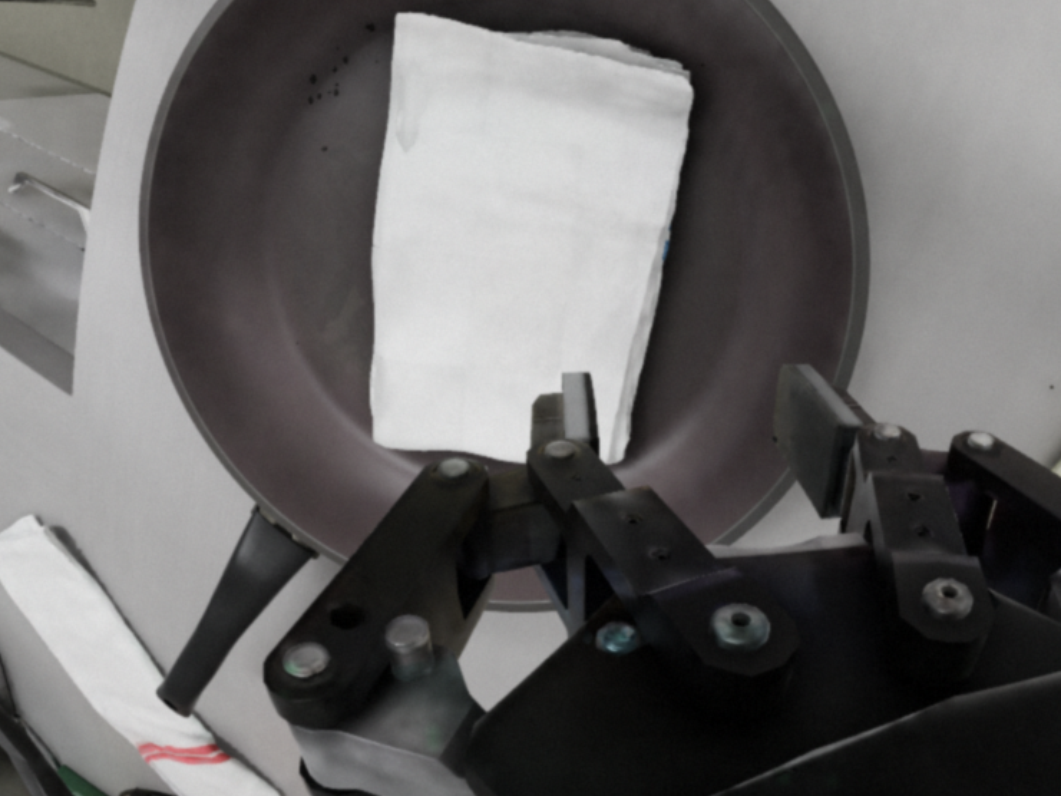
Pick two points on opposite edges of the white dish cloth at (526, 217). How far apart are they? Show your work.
True size ≈ 18.9 cm
Endpoints: (499, 460), (547, 31)
Apparent size = √((547 - 499)² + (460 - 31)²) = 432 px
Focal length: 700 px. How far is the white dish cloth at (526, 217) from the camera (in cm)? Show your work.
Distance from the camera = focal length × true size / apparent size = 700 × 18.9 / 432 = 30.6 cm
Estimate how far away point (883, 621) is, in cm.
7.4
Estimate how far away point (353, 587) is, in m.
0.088
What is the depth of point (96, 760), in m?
0.588
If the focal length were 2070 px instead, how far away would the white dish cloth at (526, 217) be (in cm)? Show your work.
Distance from the camera = focal length × true size / apparent size = 2070 × 18.9 / 432 = 90.6 cm
